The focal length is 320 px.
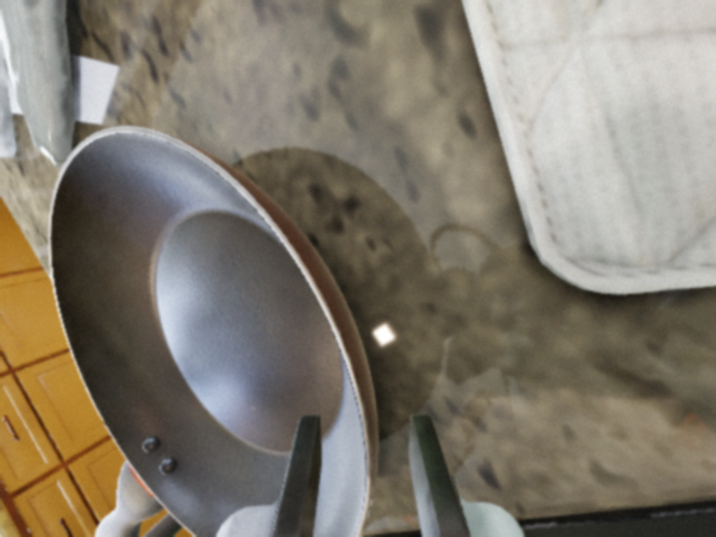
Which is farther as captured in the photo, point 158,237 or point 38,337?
point 38,337

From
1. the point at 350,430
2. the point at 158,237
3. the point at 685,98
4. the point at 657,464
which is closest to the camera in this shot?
the point at 685,98

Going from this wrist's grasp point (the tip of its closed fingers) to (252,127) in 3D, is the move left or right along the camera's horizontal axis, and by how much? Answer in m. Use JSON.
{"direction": "left", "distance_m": 0.049}

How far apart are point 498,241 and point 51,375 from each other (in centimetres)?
197.2

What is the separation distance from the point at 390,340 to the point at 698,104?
10.8cm

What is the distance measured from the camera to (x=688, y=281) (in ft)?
0.245

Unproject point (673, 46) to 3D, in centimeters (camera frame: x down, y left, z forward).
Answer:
(-4.7, -6.7, 6.7)

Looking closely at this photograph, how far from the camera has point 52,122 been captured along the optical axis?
193 mm

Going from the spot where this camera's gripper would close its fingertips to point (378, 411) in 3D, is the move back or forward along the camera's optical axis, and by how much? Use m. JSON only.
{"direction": "forward", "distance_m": 0.038}

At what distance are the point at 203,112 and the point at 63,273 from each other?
0.397 ft

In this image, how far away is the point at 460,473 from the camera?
13.0 cm

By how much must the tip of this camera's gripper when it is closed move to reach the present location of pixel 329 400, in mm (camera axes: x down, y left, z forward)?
(5, 16, 41)

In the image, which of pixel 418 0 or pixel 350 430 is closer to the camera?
pixel 418 0

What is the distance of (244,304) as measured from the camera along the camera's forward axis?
15.8cm

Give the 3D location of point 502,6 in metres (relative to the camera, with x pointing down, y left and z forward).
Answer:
(-0.066, -0.036, 0.079)

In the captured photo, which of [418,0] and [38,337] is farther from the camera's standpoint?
[38,337]

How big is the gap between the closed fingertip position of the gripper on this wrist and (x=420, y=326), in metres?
0.044

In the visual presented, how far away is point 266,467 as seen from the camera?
7.01 inches

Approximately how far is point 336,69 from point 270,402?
0.157 m

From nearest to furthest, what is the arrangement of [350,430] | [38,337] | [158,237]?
[350,430]
[158,237]
[38,337]

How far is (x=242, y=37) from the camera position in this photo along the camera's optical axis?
12.9cm

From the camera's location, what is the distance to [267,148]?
136mm

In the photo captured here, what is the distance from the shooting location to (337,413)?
0.477 feet

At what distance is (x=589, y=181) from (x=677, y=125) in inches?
0.72

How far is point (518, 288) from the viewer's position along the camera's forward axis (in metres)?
0.102

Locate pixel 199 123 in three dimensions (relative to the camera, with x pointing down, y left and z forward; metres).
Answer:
(-0.070, 0.076, 0.152)

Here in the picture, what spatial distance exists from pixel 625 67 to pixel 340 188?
0.284 ft
